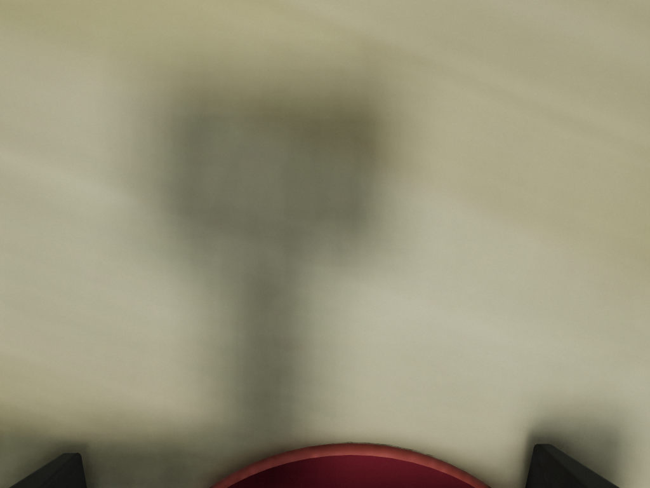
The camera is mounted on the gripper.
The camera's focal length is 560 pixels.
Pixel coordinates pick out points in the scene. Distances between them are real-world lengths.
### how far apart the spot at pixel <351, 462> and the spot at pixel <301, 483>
~10 mm

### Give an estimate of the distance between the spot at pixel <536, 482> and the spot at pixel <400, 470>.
~25 mm

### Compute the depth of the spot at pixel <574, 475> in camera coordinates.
~90 mm

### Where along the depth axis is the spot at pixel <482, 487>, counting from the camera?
~106 mm

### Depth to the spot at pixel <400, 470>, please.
~105 mm

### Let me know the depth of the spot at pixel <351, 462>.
~104 mm

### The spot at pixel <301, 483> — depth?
~105 mm

